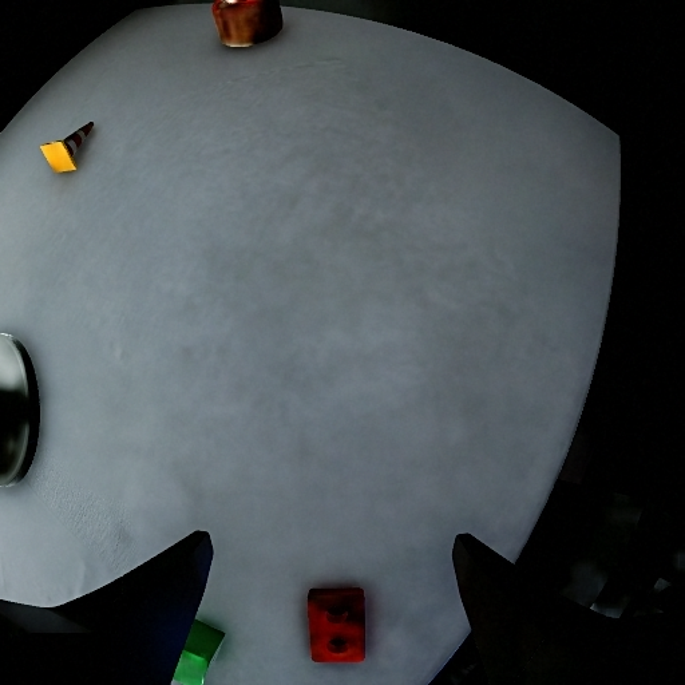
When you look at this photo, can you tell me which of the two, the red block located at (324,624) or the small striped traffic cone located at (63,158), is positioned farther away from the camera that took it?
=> the small striped traffic cone
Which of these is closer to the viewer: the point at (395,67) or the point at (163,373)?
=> the point at (163,373)
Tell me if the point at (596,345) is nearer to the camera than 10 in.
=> yes
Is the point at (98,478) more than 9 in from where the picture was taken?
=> no
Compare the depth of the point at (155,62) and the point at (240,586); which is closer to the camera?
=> the point at (240,586)
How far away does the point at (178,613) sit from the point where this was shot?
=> 2.6 in
